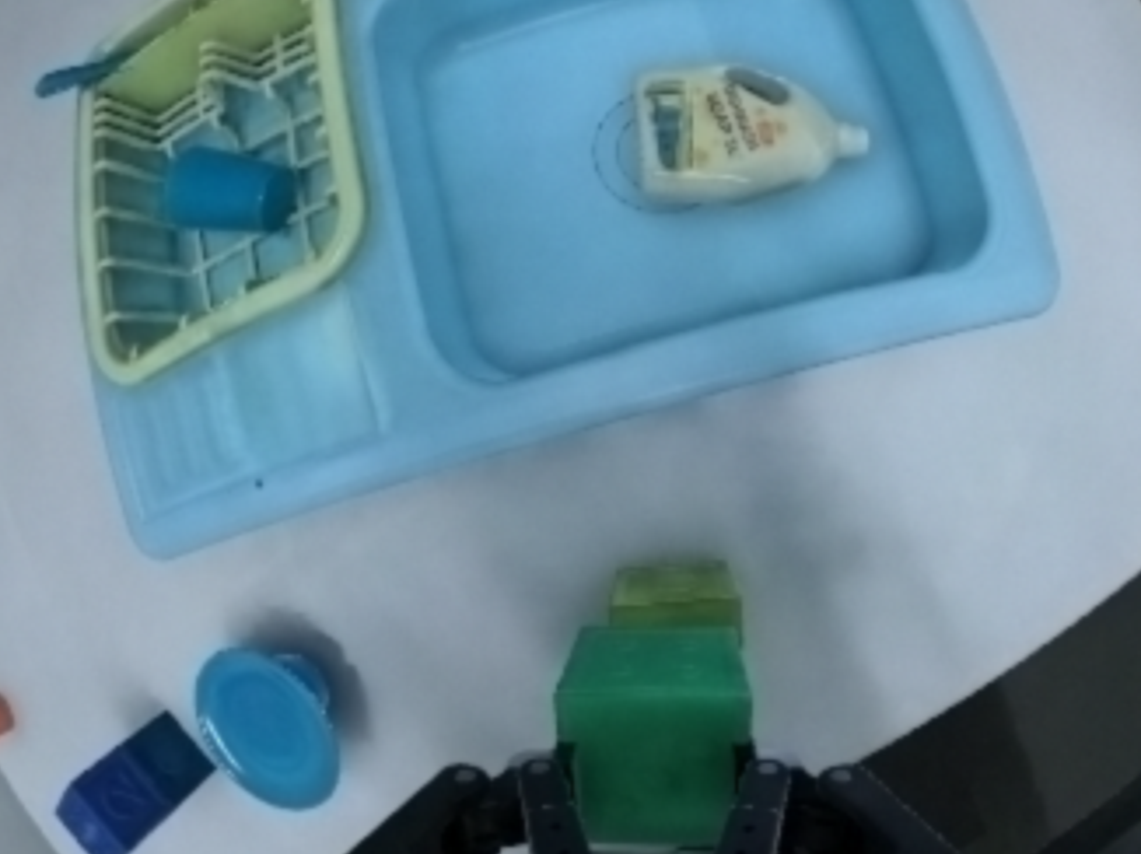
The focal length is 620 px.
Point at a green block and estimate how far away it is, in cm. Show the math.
Position in the image: (635, 691)
Edge pixels: (556, 736), (751, 736)
Apparent span = 751 - 556 = 195 px
True span ≈ 5.4 cm
Distance from the camera = focal length * true span / apparent span = 620 * 5.4 / 195 = 17.2 cm
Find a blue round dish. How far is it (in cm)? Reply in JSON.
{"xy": [271, 726], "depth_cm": 27.3}
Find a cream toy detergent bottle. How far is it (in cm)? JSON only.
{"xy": [687, 127], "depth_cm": 20.6}
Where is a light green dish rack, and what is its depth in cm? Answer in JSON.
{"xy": [166, 71], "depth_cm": 17.4}
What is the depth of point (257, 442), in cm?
19.2
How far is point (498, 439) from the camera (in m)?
0.192
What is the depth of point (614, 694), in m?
0.162
